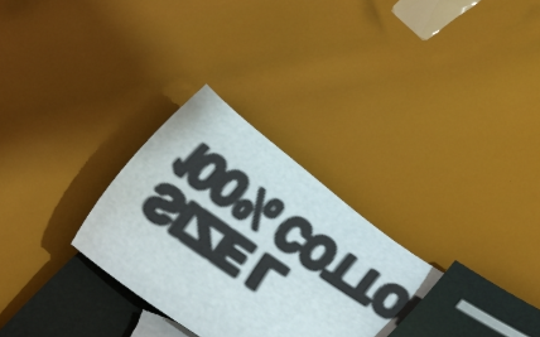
From the lens, the tag at 213,266 is about 41.5 cm away.
The depth of the spot at 172,312 is 41.0 cm.
The spot at 106,312 lies at a distance from the tag at 213,266 of about 2.1 cm.
Along the camera's viewing axis, the spot at 189,131 is 43.0 cm out.
The camera depth at the spot at 316,230 is 42.4 cm.
The z-distance from the camera to the spot at 25,318 is 41.7 cm.
The spot at 172,312 and the spot at 10,336 are 3.0 cm apart.
